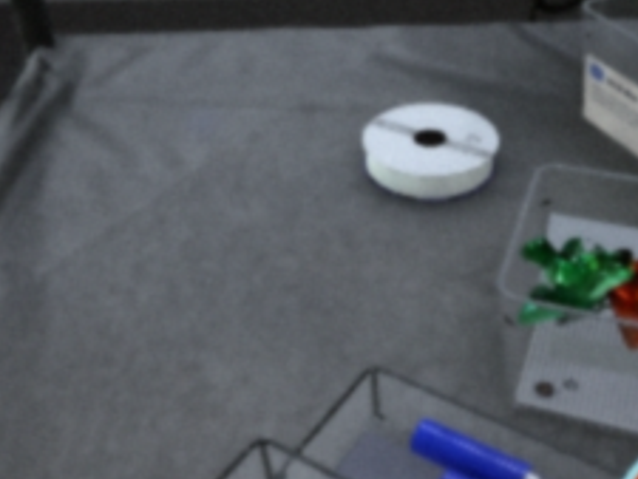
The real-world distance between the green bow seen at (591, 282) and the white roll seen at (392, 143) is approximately 19.3cm.
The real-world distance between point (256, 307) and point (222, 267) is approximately 3.9cm.
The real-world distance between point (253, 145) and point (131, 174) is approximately 8.3cm.
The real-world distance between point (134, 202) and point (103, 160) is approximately 5.6cm.
